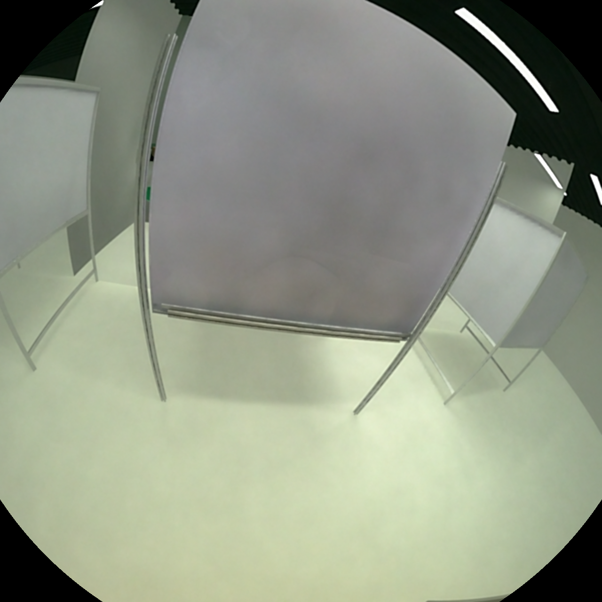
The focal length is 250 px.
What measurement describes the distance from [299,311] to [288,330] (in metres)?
0.095

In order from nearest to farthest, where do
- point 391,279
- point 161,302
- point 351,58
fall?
point 351,58, point 161,302, point 391,279

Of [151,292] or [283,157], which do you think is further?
[151,292]

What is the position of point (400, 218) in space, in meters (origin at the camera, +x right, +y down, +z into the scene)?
(0.358, -0.295, 0.812)

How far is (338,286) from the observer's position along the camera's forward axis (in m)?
0.946

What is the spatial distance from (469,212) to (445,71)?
22.87 inches

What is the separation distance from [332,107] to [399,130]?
0.748 ft

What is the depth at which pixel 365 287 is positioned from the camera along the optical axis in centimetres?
96.9

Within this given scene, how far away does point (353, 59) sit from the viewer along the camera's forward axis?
0.467 metres

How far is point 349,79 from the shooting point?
508 millimetres

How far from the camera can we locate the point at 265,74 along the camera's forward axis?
47.5cm

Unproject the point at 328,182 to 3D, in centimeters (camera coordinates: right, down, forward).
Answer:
(8.5, -36.5, 70.4)

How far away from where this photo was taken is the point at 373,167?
68.9cm

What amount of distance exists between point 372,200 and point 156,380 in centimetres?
129.8

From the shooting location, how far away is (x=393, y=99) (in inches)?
21.76

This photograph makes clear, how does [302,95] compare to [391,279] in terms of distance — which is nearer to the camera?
[302,95]

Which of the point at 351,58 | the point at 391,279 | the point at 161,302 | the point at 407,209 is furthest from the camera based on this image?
the point at 391,279

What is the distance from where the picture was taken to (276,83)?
498 millimetres

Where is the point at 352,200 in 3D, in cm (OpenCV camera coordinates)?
(16.7, -32.6, 75.0)

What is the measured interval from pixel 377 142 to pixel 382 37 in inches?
14.94

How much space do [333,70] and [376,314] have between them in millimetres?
956

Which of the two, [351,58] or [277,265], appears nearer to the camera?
[351,58]

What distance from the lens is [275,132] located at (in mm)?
589
